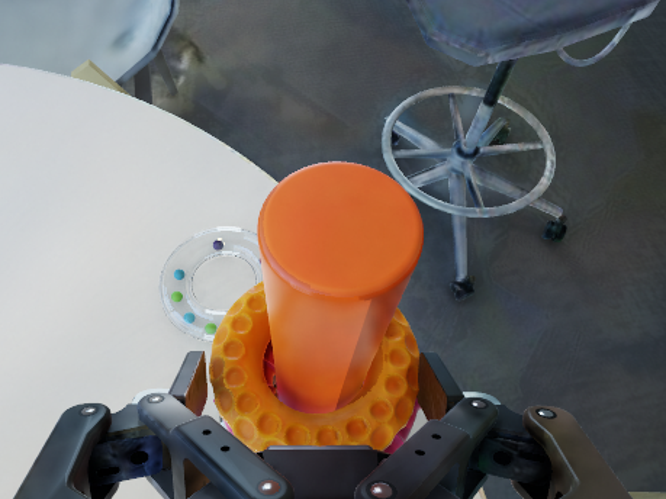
To grasp the clear ring seen at (179, 312), the jaws have to slide left.
Along the gripper's pointing direction, the clear ring seen at (179, 312) lies ahead of the fingertips by 0.086 meters.
